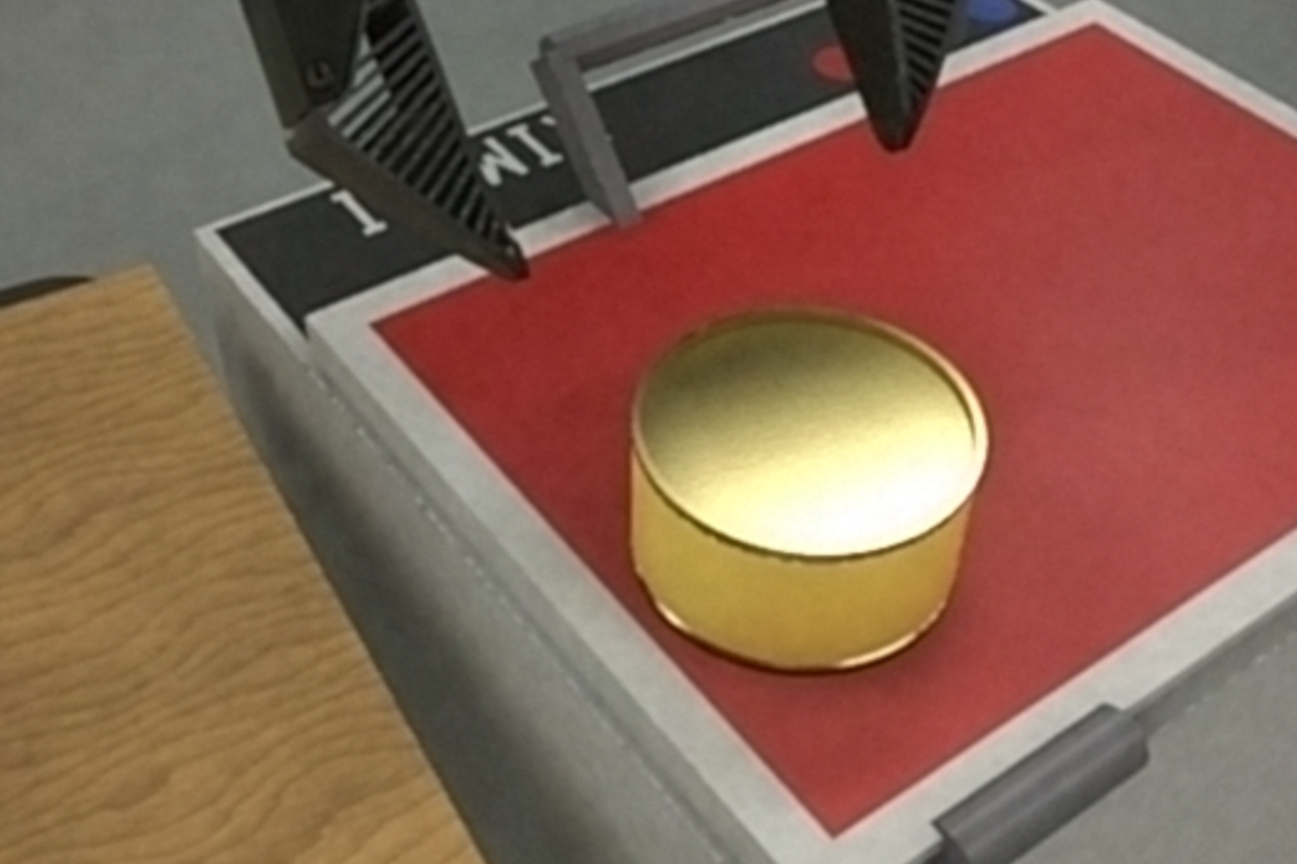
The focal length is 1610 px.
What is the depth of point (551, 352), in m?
0.414
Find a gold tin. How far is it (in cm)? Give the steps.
Pixel: (740, 434)
Edges: (804, 677), (811, 306)
Size in pixels = √((811 − 804)² + (677 − 306)²) = 371 px
Real size ≈ 8.5 cm
Distance from the camera = focal length × real size / size in pixels = 1610 × 8.5 / 371 = 36.9 cm
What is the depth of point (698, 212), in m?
0.458
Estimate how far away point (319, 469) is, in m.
0.460
